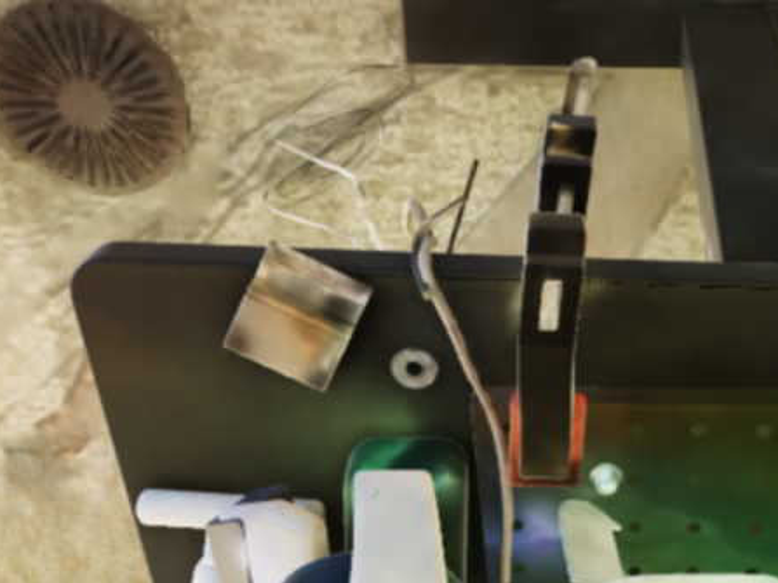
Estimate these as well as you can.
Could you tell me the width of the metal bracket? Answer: approx. 42 mm
